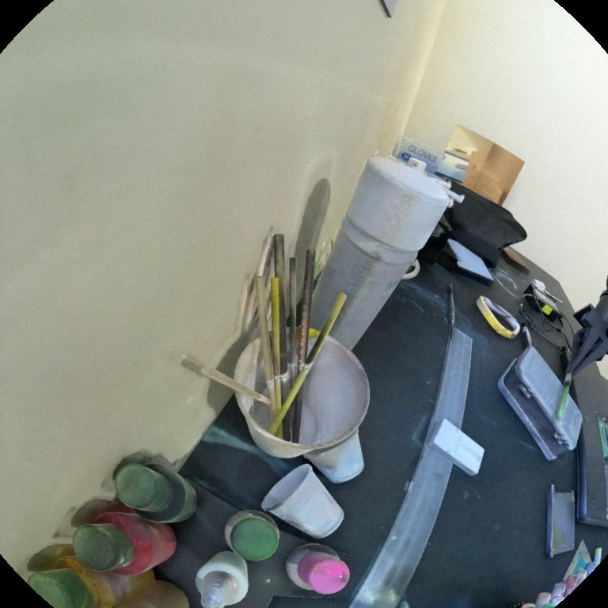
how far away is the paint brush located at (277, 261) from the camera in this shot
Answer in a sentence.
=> The distance from the camera to the paint brush located at (277, 261) is 17 centimetres.
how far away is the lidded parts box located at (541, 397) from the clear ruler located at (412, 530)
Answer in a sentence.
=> The straight-line distance between the clear ruler located at (412, 530) and the lidded parts box located at (541, 397) is 25 centimetres.
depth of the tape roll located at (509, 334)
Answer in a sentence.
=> From where the picture was taken, the tape roll located at (509, 334) is about 39 centimetres away.
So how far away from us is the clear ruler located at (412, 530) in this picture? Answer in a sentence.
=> From the viewpoint of this photo, the clear ruler located at (412, 530) is 17 centimetres away.
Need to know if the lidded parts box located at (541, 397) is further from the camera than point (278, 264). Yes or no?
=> yes
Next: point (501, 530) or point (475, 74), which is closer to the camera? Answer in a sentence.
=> Comparing point (501, 530) and point (475, 74), the smaller distance from the camera belongs to point (501, 530).
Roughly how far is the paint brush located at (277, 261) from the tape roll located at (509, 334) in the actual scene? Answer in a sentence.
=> The actual distance between the paint brush located at (277, 261) and the tape roll located at (509, 334) is close to 46 centimetres.
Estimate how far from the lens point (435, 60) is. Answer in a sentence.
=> The distance between the lens and point (435, 60) is 53 centimetres.
